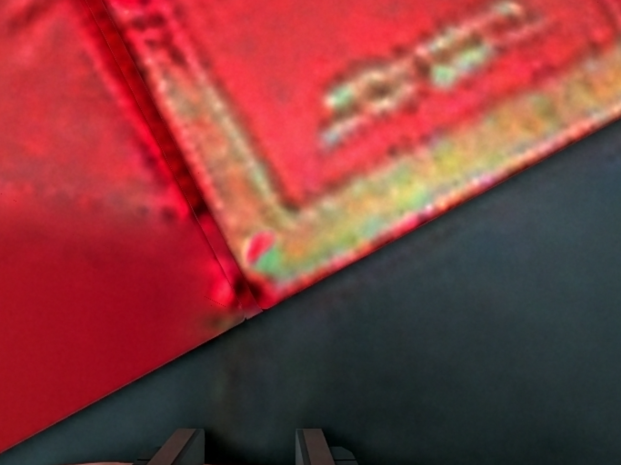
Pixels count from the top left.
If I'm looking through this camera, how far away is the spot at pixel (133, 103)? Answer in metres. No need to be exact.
approx. 0.14 metres

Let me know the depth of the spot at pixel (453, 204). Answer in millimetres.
approx. 142 millimetres

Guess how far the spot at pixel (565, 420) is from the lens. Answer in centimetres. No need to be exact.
approx. 14 centimetres

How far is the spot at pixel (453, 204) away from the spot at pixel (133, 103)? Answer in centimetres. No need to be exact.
approx. 10 centimetres

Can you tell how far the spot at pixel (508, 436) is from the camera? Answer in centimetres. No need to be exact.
approx. 14 centimetres

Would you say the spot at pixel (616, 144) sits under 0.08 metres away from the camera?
no

